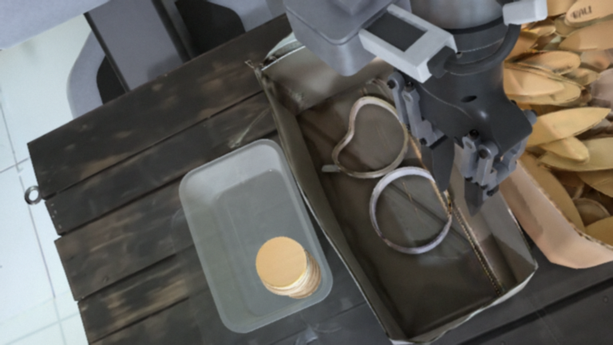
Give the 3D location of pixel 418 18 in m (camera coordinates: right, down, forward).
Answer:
(0.045, -0.061, 0.275)

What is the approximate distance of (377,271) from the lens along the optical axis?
703mm

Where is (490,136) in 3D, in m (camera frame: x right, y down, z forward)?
(0.102, -0.020, 0.384)

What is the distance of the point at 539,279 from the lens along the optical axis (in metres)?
0.671

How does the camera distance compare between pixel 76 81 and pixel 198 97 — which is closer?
pixel 198 97

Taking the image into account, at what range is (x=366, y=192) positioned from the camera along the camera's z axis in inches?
28.63

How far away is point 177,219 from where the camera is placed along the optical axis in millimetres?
770

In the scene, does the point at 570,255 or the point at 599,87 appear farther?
the point at 599,87

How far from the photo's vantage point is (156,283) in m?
0.755

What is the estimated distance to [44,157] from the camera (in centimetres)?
82.8

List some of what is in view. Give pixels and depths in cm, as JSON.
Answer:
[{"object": "stacked disc", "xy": [287, 269], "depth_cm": 62.8}, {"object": "tape ring", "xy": [397, 174], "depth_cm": 71.4}]

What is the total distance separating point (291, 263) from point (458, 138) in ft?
0.843

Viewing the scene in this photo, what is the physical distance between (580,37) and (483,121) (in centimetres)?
32.4

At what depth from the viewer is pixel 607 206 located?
24.54 inches

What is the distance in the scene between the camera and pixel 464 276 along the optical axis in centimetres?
68.3

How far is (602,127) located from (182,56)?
740 millimetres

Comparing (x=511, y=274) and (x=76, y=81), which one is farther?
(x=76, y=81)

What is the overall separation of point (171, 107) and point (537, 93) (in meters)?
0.409
